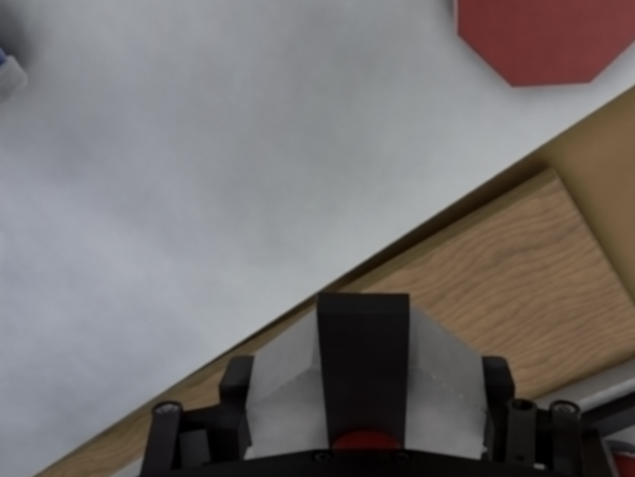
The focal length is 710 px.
Measured from the fingertips, the red cover at pixel (533, 19) is 12 cm away.
